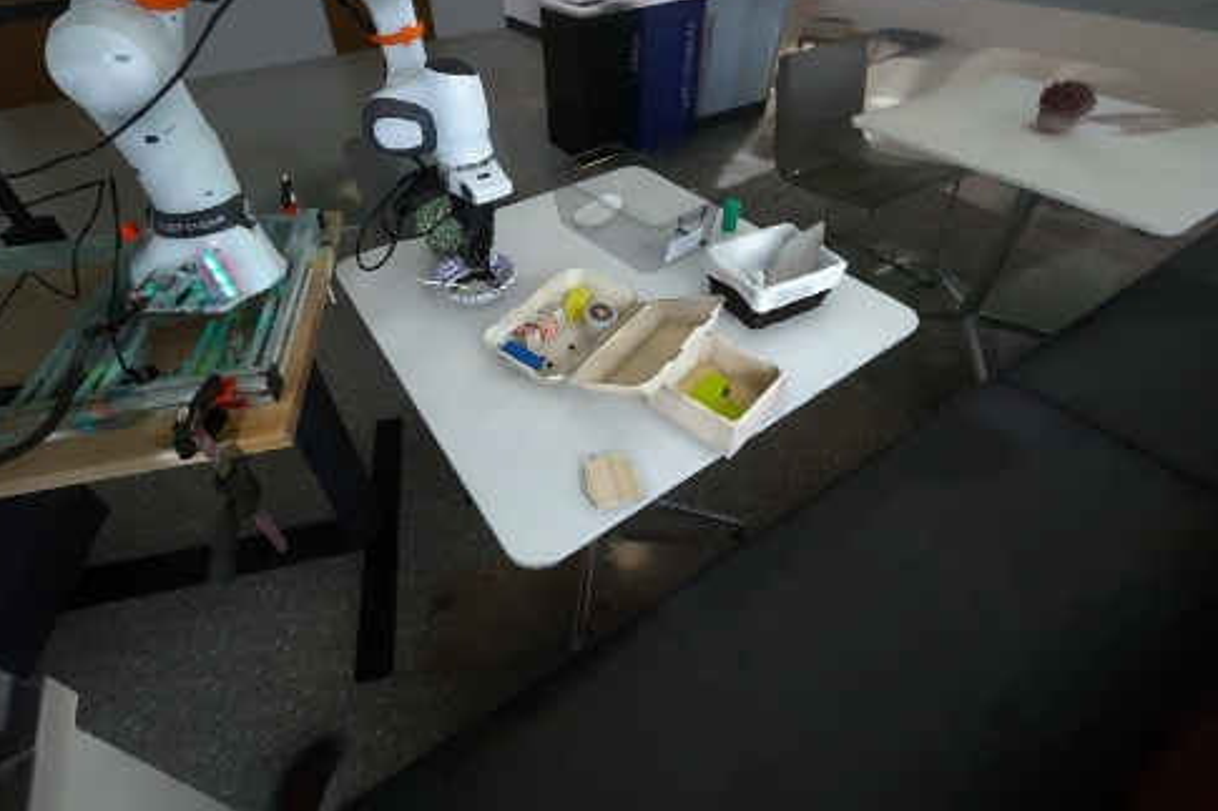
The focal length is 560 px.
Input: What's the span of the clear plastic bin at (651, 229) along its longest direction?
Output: Taking its longest dimension, the clear plastic bin at (651, 229) measures about 355 mm.
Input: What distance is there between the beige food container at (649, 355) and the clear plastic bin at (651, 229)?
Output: The Euclidean distance from the beige food container at (649, 355) to the clear plastic bin at (651, 229) measures 247 mm.
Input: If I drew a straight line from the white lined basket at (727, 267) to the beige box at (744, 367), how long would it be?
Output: The direct distance between the white lined basket at (727, 267) and the beige box at (744, 367) works out to 181 mm.
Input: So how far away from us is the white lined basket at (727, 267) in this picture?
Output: The camera sees the white lined basket at (727, 267) at a depth of 895 mm.
